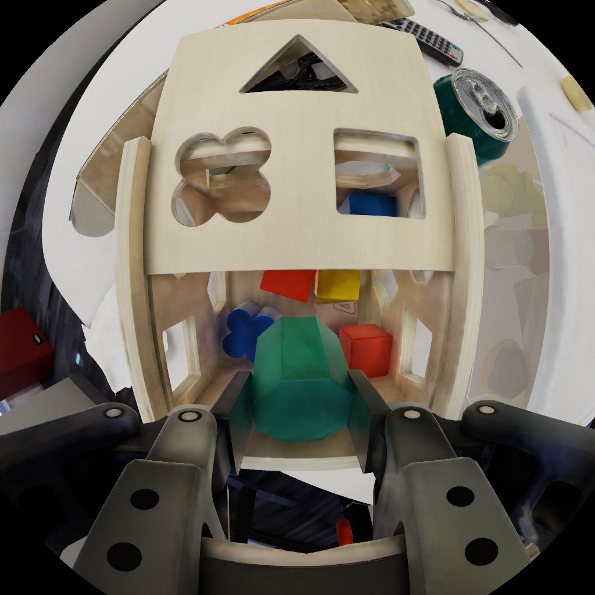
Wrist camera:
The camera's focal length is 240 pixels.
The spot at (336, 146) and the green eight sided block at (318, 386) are 87 mm apart.
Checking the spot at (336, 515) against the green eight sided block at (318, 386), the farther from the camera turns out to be the spot at (336, 515).
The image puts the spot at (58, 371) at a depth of 1062 mm.
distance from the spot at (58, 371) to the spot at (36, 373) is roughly 186 mm
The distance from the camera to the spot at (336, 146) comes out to 81 mm.
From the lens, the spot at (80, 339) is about 1021 mm away.
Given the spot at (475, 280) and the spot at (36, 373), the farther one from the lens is the spot at (36, 373).
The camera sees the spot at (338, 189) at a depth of 134 mm.
